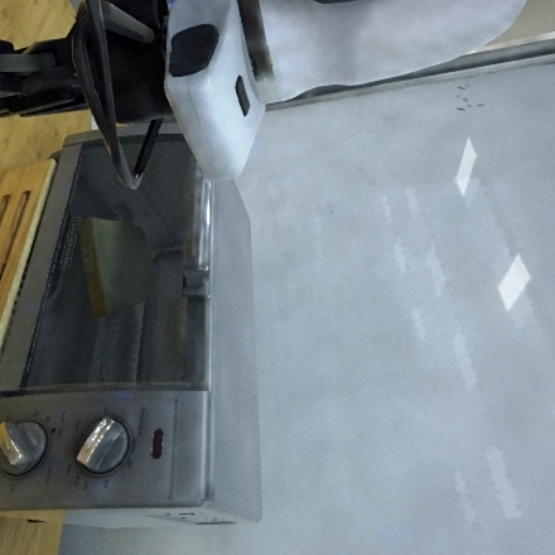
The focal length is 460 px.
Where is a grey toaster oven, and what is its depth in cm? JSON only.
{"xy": [143, 396], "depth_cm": 35.5}
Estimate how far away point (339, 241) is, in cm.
74.8
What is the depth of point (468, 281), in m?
0.664
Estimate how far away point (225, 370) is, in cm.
41.5
